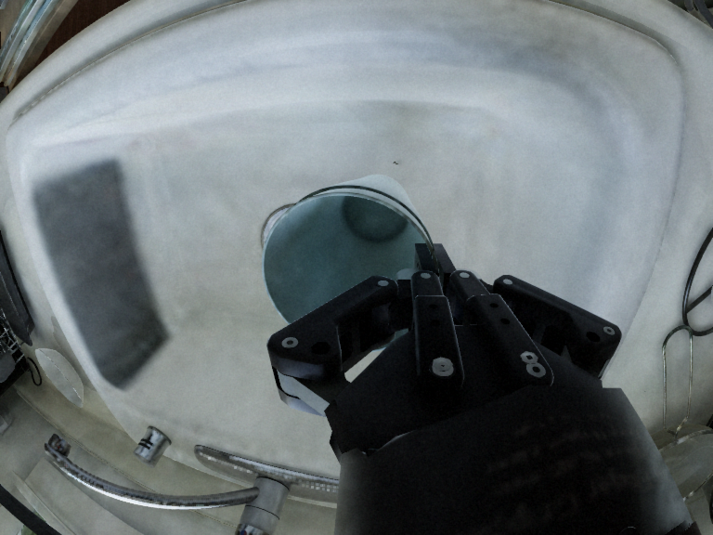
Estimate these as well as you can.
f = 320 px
gripper to point (571, 280): go left or go right? right
Point (208, 145), left or right of the fingertips, and how much? Report lengths in millimetres. 242 left
Teleop check — nudging the hand 67 mm forward, would it still be short of point (63, 152)? True or false? true
Point (63, 152) sits on which side of the fingers, left or right? left
